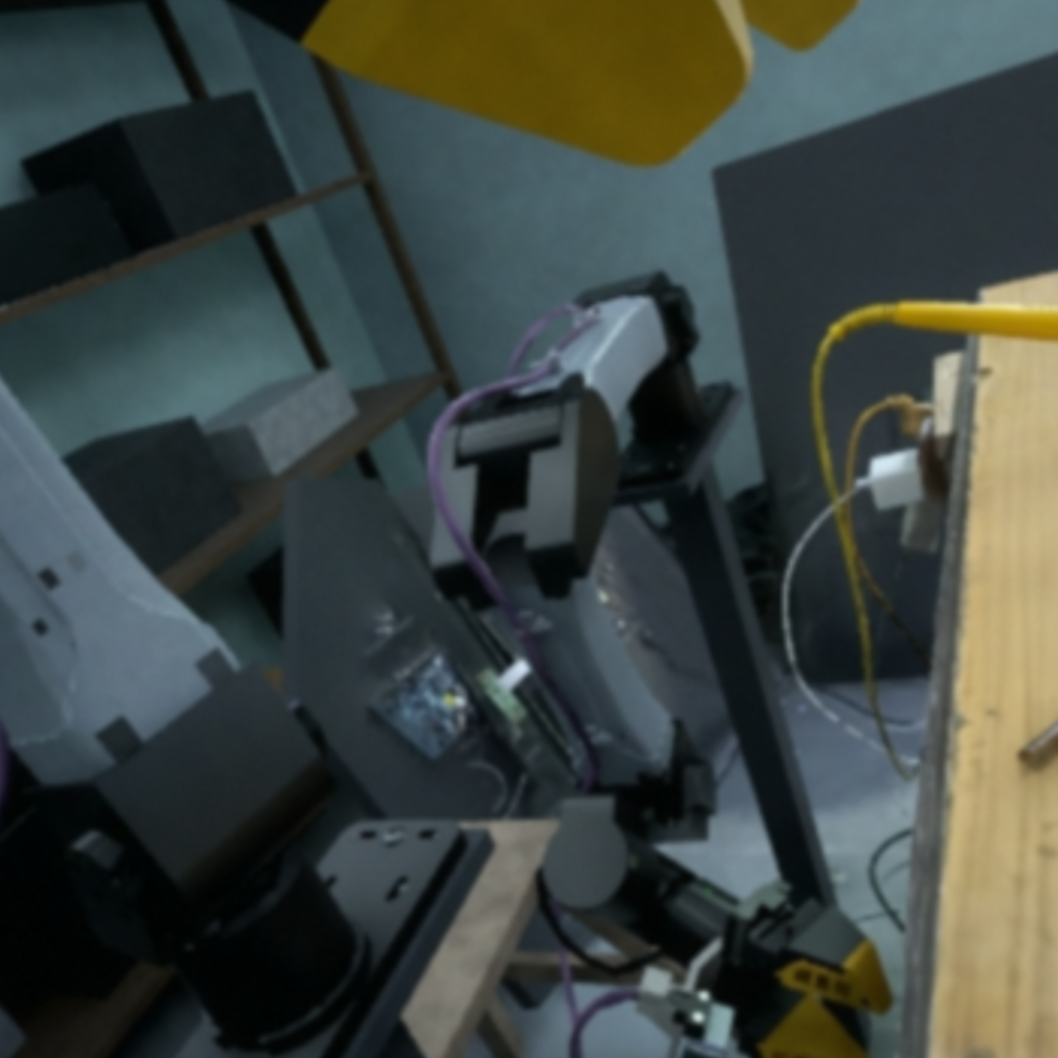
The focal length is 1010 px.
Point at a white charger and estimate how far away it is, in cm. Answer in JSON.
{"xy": [887, 480], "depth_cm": 100.0}
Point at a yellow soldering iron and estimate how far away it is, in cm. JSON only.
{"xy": [969, 314], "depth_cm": 63.4}
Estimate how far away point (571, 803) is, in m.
0.627
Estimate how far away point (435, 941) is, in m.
0.443
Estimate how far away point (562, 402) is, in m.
0.582
